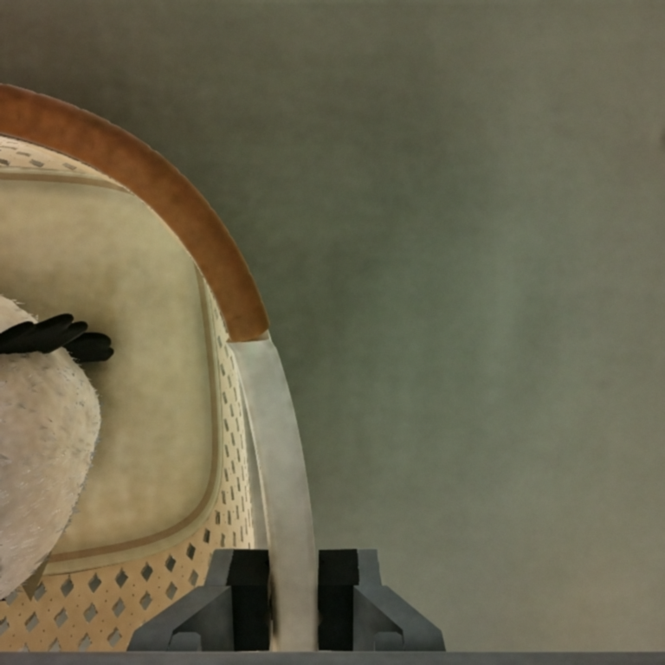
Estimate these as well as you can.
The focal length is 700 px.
> Could you estimate how far the spot at pixel <274, 138> is from the camera?
288 millimeters.
> Could you estimate how far the spot at pixel <134, 0> is from the camera?
274 millimeters.
> Could you estimate how far the spot at pixel <207, 81> is from the camera?
282 millimeters.
> Could you estimate how far the spot at pixel <488, 385> is from the camera?
320 millimeters.
